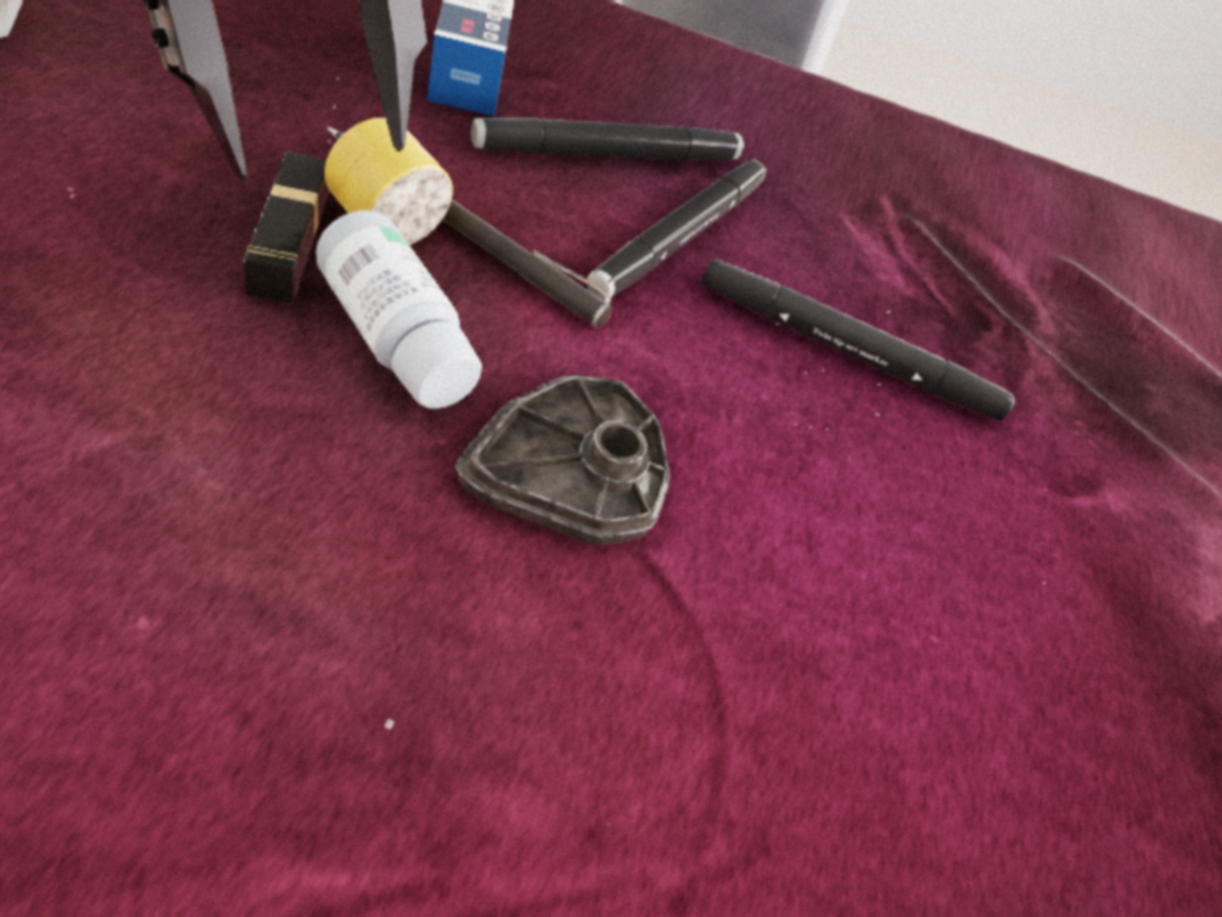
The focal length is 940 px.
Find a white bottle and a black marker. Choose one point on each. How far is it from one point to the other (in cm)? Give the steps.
White bottle: pixel (392, 300), depth ≈ 32.7 cm
Black marker: pixel (815, 327), depth ≈ 41.4 cm
Gap in the image plane ≈ 16.6 cm
Depth gap = 41.4 - 32.7 = 8.7 cm
Straight-line distance = √(gap in the image plane² + depth gap²) = √(16.6² + 8.7²) = 18.7 cm
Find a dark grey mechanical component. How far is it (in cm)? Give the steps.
Pixel: (573, 464)
Edge pixels: (490, 419), (668, 486)
Size in pixels = √((668 - 490)² + (486 - 419)²) = 190 px
Real size ≈ 6.8 cm
Depth = focal length × real size / size in pixels = 940 × 6.8 / 190 = 33.6 cm
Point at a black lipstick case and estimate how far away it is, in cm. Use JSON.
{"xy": [311, 183], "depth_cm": 37.5}
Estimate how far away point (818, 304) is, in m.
0.415
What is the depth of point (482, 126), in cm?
43.9
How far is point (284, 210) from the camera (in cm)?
36.1
